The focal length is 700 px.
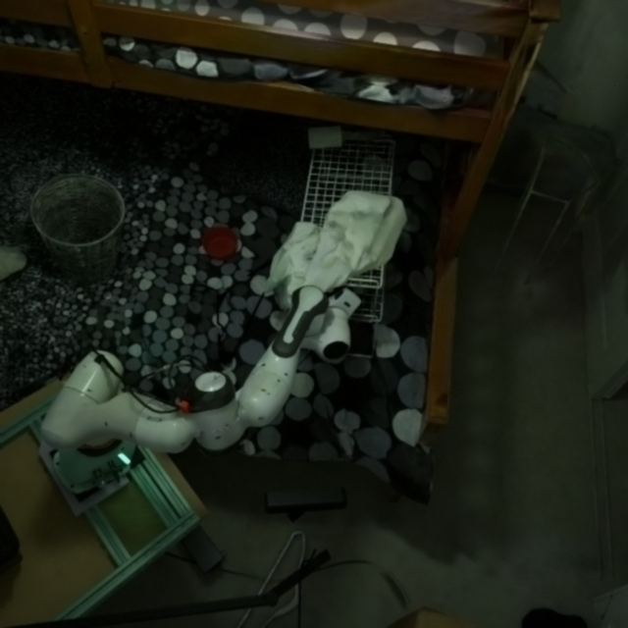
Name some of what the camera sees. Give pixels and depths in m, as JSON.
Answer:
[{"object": "woven basket", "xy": [70, 258], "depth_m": 2.125}, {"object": "white cloth", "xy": [333, 252], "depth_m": 1.880}, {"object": "red bowl", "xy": [223, 250], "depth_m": 2.401}]

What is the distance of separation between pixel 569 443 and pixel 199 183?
1836 millimetres

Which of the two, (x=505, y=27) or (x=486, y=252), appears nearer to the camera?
(x=505, y=27)

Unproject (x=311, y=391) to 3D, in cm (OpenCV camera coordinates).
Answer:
(-0.8, 24.1, 217.9)

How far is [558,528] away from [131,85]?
7.316 ft

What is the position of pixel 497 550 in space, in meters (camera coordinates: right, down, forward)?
(0.705, 0.913, 2.688)

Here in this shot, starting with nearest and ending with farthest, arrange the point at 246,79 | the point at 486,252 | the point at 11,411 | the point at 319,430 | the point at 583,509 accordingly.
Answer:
1. the point at 246,79
2. the point at 11,411
3. the point at 319,430
4. the point at 583,509
5. the point at 486,252

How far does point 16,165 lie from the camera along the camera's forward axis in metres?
2.529

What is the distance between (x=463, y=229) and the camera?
2101mm

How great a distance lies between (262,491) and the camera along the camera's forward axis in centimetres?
275.9

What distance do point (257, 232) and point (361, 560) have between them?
1.293 m

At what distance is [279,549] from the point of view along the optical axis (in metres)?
2.654

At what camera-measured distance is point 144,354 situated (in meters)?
2.195

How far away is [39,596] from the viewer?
1797mm

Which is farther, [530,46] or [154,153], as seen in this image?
[154,153]

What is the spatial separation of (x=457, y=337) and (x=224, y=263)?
1254 millimetres

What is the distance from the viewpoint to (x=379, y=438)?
221.1cm

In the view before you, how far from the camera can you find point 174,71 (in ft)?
5.835
